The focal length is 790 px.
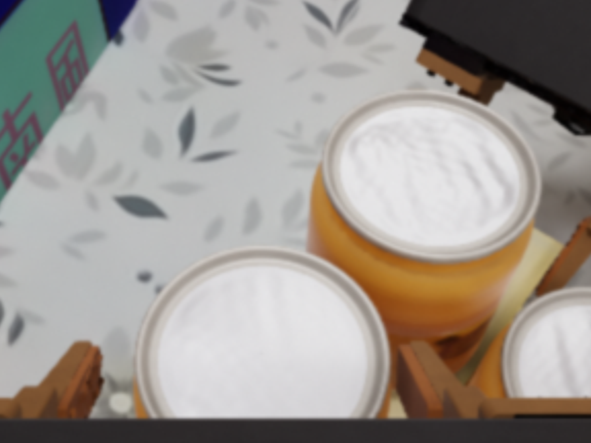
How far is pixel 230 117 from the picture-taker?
51.4cm

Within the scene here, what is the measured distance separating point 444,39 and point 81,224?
0.835ft

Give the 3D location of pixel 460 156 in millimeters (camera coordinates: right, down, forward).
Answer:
(47, -19, 230)

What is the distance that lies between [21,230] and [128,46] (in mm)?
164

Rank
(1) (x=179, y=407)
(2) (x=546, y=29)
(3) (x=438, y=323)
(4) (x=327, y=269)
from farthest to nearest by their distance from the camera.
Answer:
(2) (x=546, y=29) > (3) (x=438, y=323) > (4) (x=327, y=269) > (1) (x=179, y=407)

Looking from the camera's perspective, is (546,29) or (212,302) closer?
(212,302)

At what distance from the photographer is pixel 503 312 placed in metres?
0.299

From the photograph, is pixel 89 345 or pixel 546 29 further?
pixel 546 29

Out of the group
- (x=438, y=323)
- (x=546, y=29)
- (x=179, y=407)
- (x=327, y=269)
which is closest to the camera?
(x=179, y=407)

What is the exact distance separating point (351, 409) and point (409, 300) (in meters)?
0.046

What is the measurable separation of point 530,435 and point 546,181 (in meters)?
0.401

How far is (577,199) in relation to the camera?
48.8 cm

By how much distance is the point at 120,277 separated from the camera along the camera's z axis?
442mm

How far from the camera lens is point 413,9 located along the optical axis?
299mm

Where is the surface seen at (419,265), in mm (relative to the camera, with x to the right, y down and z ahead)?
(33, 12, 214)

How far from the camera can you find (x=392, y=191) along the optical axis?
22.2 centimetres

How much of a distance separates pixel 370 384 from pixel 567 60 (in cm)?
14.8

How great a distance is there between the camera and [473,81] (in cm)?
29.6

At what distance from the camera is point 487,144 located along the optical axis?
234 millimetres

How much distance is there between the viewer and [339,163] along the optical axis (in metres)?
0.228

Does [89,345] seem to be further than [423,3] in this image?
No

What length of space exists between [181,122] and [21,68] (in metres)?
0.106

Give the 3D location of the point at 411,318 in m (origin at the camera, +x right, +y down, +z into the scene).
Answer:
(0.033, 0.028, 0.230)
